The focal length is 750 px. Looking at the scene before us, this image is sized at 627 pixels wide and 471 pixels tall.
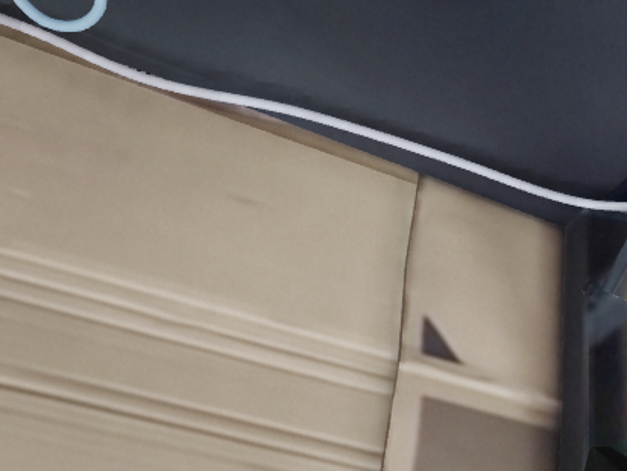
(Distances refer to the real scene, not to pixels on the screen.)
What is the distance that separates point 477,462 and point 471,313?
10.1 centimetres

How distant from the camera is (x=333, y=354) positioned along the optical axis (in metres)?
0.48

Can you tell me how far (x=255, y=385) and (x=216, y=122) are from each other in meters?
0.19

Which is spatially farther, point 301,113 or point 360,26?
point 301,113

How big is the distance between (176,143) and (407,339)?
0.665ft

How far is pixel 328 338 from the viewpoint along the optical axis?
1.578 ft

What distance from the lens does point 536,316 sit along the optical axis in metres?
0.52

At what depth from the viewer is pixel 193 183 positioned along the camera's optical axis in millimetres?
504

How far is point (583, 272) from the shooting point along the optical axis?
1.682 ft

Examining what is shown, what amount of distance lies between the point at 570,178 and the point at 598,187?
0.074ft

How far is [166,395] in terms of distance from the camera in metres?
0.44

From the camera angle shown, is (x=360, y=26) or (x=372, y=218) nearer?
(x=360, y=26)

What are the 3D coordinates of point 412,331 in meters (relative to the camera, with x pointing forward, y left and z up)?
(0.476, -0.064, -0.062)

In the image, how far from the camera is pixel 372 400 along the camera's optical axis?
0.47 m

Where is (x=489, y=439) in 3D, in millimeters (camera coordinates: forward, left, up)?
(457, -111, -129)

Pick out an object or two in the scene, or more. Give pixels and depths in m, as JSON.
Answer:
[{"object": "white cable", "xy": [419, 148], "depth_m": 0.500}, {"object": "brown cardboard sheet", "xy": [494, 400], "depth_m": 0.472}]

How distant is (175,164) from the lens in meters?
0.51

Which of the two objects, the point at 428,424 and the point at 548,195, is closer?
the point at 428,424
